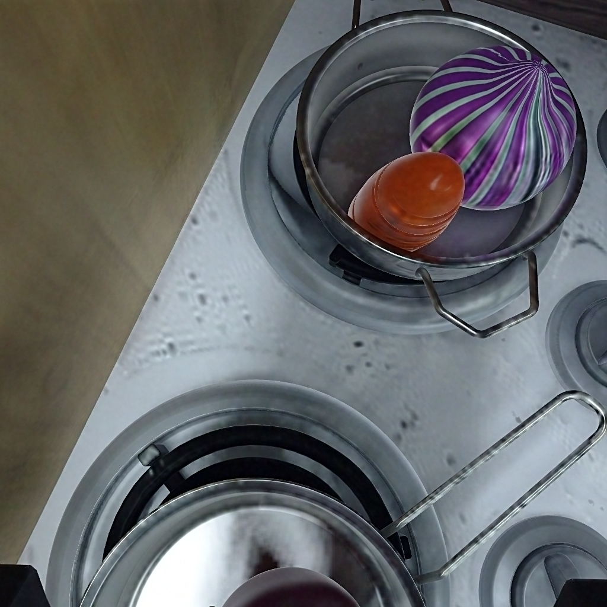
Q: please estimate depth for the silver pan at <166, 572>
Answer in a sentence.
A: From the lens, the silver pan at <166, 572> is about 18.0 centimeters away.
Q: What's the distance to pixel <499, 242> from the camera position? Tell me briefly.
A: The camera's distance to pixel <499, 242> comes out to 21.4 centimeters.
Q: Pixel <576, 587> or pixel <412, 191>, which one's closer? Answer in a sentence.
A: In the comparison between pixel <412, 191> and pixel <576, 587>, the closer to the camera is pixel <576, 587>.
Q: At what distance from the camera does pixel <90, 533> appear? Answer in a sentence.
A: From the viewpoint of this photo, pixel <90, 533> is 19.6 centimeters away.
